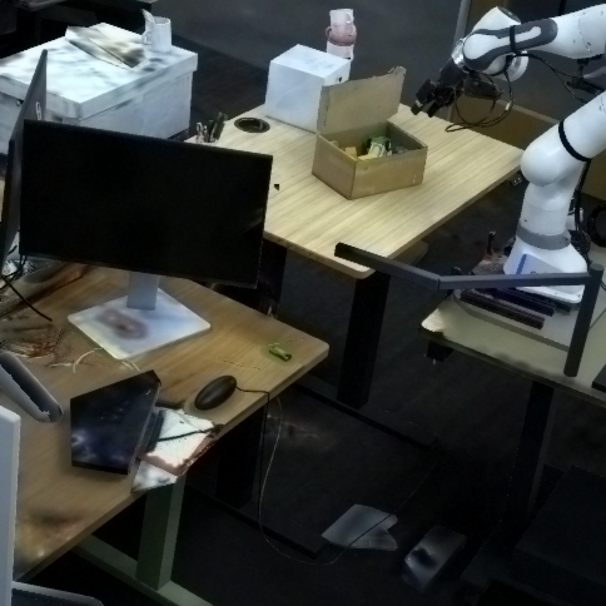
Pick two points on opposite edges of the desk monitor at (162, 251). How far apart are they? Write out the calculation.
True size ≈ 52.8 cm
Endpoints: (18, 231), (259, 265)
Size in the image = sqrt((259 - 18)^2 + (265 - 231)^2) = 243 px
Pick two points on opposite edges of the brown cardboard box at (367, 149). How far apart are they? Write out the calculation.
True size ≈ 28.5 cm
Endpoints: (350, 81), (378, 194)
Size in the image = sqrt((378 - 350)^2 + (194 - 81)^2) = 116 px
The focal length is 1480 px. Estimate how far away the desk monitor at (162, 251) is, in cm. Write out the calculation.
Distance from the camera = focal length * true size / size in the image = 1480 * 52.8 / 243 = 321.6 cm
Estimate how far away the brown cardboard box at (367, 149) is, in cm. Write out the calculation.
Distance from the camera = focal length * true size / size in the image = 1480 * 28.5 / 116 = 363.6 cm
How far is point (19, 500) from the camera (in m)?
2.777
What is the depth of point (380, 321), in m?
4.313
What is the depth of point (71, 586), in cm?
361.8
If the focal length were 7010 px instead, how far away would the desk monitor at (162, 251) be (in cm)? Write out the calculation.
Distance from the camera = focal length * true size / size in the image = 7010 * 52.8 / 243 = 1523.2 cm
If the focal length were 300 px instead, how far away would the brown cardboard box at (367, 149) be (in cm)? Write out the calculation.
Distance from the camera = focal length * true size / size in the image = 300 * 28.5 / 116 = 73.7 cm
